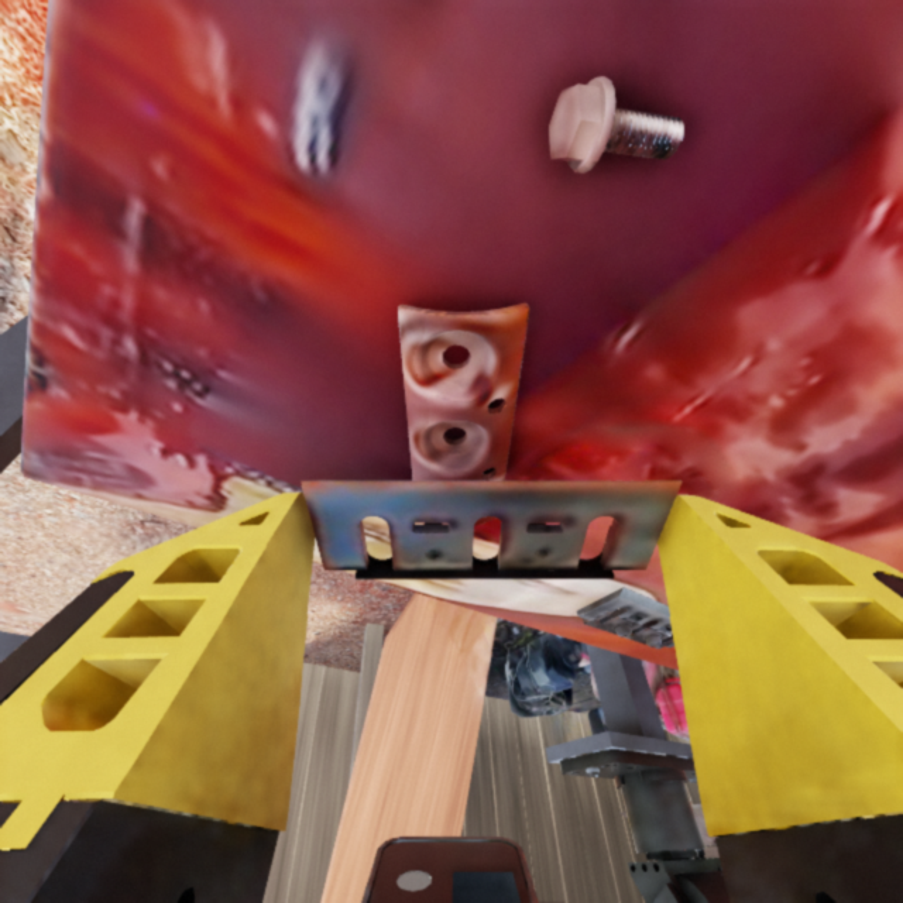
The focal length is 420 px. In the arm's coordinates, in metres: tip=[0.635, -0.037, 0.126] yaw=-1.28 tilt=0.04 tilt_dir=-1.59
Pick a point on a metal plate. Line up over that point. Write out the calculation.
Metal plate: at (486, 371)
Where the gripper would land: (477, 435)
Offset right in the image: about 0.001 m
Offset up in the image: about 0.023 m
Image right, in the arm's axes = (cos(yaw), sin(yaw)) = (cos(-1.28), sin(-1.28)) = (0.287, -0.958)
Image up, in the arm's axes = (-sin(yaw), cos(yaw)) = (0.958, 0.287)
Move = offset right * image right + offset up * image up = 0.001 * (0.287, -0.958) + 0.023 * (0.958, 0.287) = (0.022, 0.006) m
Target = tip + move = (0.635, -0.037) + (0.022, 0.006) = (0.657, -0.031) m
Length of the move = sqrt(0.022^2 + 0.006^2) = 0.023 m
Lined up already (within 0.02 m)? 0.023 >= 0.02, so no
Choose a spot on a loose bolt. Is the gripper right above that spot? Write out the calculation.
Loose bolt: at (584, 107)
Where the gripper would land: (477, 435)
Offset right in the image: about 0.012 m
Offset up in the image: about 0.075 m
Image right, in the arm's axes = (cos(yaw), sin(yaw)) = (cos(-1.28), sin(-1.28)) = (0.287, -0.958)
Image up, in the arm's axes = (-sin(yaw), cos(yaw)) = (0.958, 0.287)
Move = offset right * image right + offset up * image up = 0.012 * (0.287, -0.958) + 0.075 * (0.958, 0.287) = (0.075, 0.010) m
Target = tip + move = (0.635, -0.037) + (0.075, 0.010) = (0.710, -0.027) m
Length of the move = sqrt(0.075^2 + 0.010^2) = 0.076 m
Lined up (within 0.02 m)? 0.076 >= 0.02, so no
